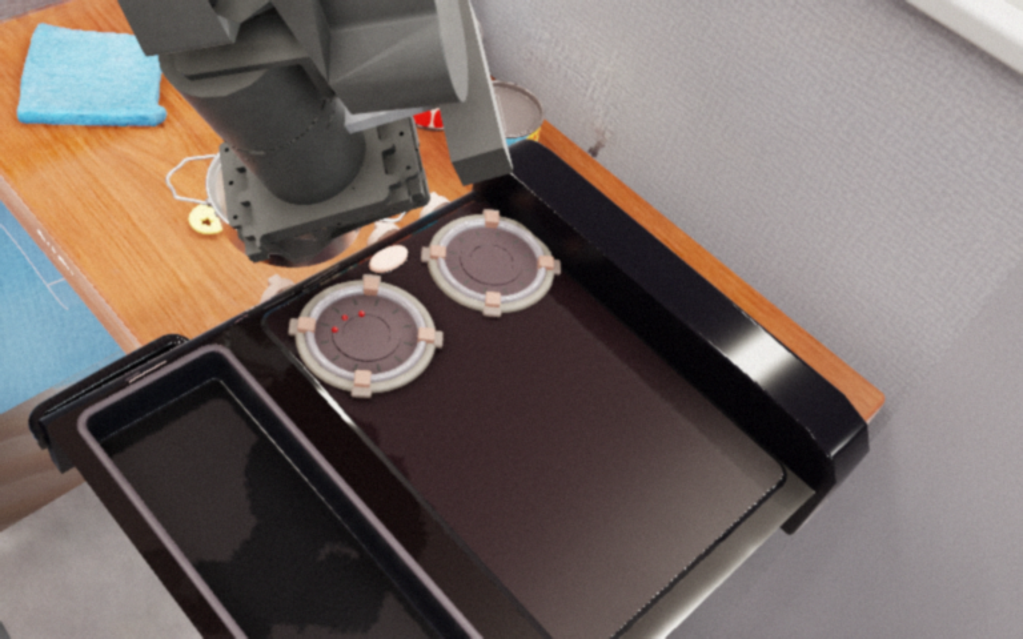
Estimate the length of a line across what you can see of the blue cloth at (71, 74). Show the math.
Actual size: about 10.4 cm
Opposite edges: (22, 72), (160, 79)
Size in the image = sqrt((160 - 22)^2 + (79 - 72)^2) = 138 px
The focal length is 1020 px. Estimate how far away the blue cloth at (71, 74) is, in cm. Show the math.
Distance from the camera = focal length * actual size / size in the image = 1020 * 10.4 / 138 = 76.9 cm
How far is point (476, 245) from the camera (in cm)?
70.6
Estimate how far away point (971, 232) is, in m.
0.64
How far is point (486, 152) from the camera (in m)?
0.46
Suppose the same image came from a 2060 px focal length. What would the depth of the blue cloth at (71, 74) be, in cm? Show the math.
Distance from the camera = focal length * actual size / size in the image = 2060 * 10.4 / 138 = 155.2 cm
